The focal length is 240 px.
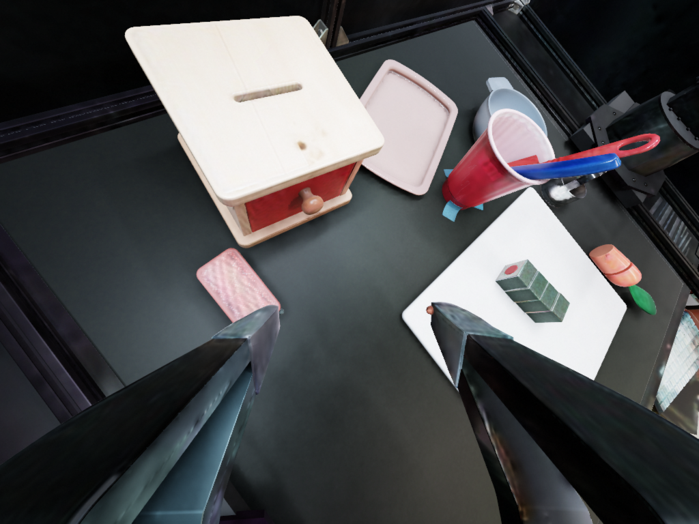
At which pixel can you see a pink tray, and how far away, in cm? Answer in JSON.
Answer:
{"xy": [414, 154], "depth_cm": 36.9}

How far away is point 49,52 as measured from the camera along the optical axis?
0.200 metres

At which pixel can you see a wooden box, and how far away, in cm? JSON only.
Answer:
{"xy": [248, 151], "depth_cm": 17.5}

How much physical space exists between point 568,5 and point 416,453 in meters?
0.950

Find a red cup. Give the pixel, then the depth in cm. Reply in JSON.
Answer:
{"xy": [502, 139], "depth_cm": 31.8}

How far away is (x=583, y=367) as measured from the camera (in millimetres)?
355

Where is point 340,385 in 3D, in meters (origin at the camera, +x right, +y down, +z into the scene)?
(-0.010, 0.132, 0.258)

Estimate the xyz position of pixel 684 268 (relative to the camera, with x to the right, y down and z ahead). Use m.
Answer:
(0.699, 0.014, 0.503)

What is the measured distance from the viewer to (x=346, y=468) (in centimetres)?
24.0

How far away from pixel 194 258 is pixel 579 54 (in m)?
0.952

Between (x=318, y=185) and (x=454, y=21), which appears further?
(x=454, y=21)

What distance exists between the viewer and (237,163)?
0.557ft

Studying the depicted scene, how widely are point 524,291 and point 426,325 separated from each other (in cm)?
14.5

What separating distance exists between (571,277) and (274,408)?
1.586ft

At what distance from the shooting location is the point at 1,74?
19.4cm

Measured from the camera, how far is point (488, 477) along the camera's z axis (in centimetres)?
28.1

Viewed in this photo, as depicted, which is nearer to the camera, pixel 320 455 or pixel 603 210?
pixel 320 455

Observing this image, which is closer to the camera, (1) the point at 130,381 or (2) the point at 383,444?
(1) the point at 130,381

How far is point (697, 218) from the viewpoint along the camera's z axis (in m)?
0.564

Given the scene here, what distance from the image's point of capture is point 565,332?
0.362 meters

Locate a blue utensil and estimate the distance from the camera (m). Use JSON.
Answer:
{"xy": [565, 170], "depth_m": 0.243}
